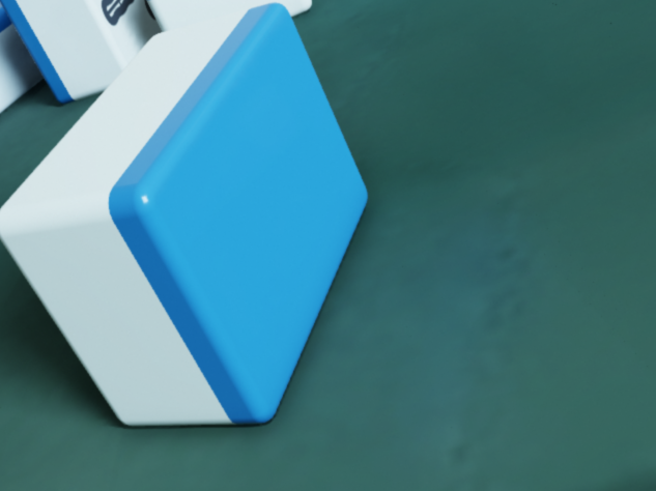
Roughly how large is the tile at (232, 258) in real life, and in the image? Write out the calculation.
True span ≈ 4.3 cm
Edges: (114, 79), (298, 359)
Apparent span = √((298 - 114)² + (359 - 79)²) = 335 px
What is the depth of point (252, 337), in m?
0.11
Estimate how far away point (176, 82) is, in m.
0.12
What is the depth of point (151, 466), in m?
0.12
